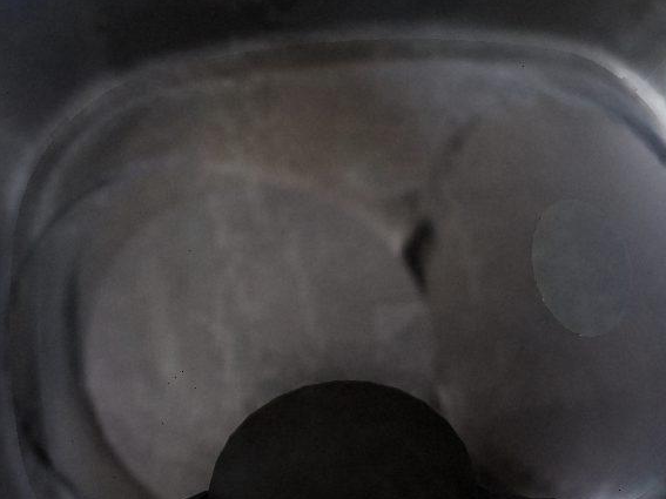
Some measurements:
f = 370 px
what is distance of pixel x=208, y=437 to the camera
Tell me briefly.
Answer: Pixel x=208, y=437 is at a depth of 14.4 centimetres.
what is distance of pixel x=518, y=487 to the camera
Tell me briefly.
Answer: Pixel x=518, y=487 is at a depth of 14.0 centimetres.
what is distance of pixel x=111, y=295 to the camera
Tell me briefly.
Answer: Pixel x=111, y=295 is at a depth of 16.0 centimetres.
what is distance of pixel x=577, y=161 to the camera
Tell me briefly.
Answer: Pixel x=577, y=161 is at a depth of 19.4 centimetres.
what is distance of pixel x=187, y=134 to the camera
Tell me briefly.
Answer: Pixel x=187, y=134 is at a depth of 18.7 centimetres.
what is distance of pixel x=491, y=222 to the camera
Tell me briefly.
Answer: Pixel x=491, y=222 is at a depth of 17.9 centimetres.
Tell me how far into the scene pixel x=645, y=157 sits, measured from the camera. Tell me briefly.
Answer: The distance between the lens and pixel x=645, y=157 is 20.2 centimetres.
